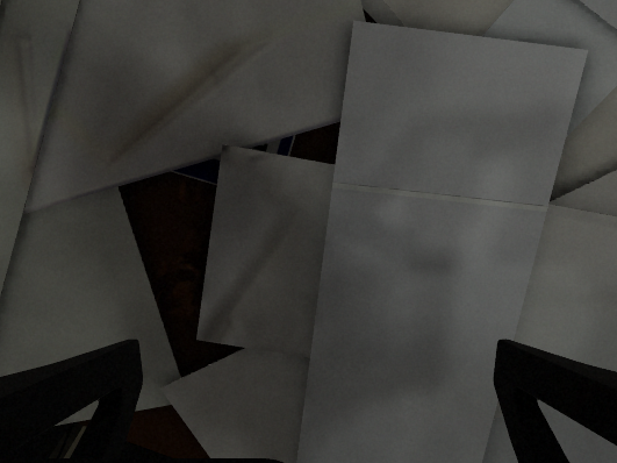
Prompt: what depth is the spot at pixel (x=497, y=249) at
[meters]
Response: about 0.237 m

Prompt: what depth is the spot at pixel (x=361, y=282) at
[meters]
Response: about 0.243 m

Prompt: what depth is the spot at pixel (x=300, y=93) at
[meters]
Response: about 0.224 m

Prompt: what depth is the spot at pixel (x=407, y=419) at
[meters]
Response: about 0.268 m

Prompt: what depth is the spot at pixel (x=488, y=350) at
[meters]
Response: about 0.255 m

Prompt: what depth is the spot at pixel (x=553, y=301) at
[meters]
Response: about 0.248 m

